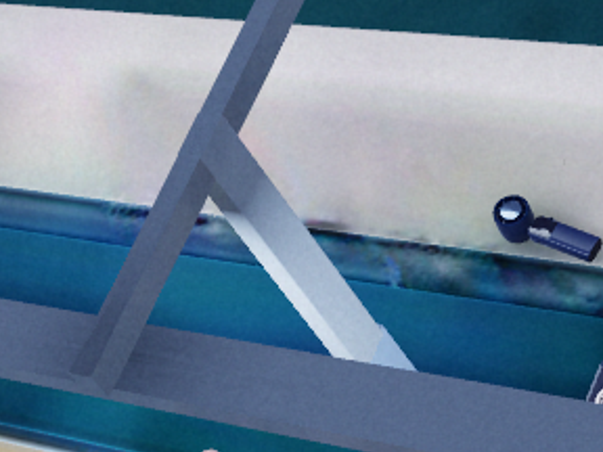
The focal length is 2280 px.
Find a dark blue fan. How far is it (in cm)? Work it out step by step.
Location: (576, 243)
Opposite edges: (494, 208), (593, 259)
Span in the image = sqrt((593 - 494)^2 + (259 - 208)^2) = 111 px
Real span ≈ 16.6 cm
Depth = focal length * real span / span in the image = 2280 * 16.6 / 111 = 341.0 cm
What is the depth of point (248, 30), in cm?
248.5
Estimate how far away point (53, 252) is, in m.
3.767
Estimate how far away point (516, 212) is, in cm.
327.3
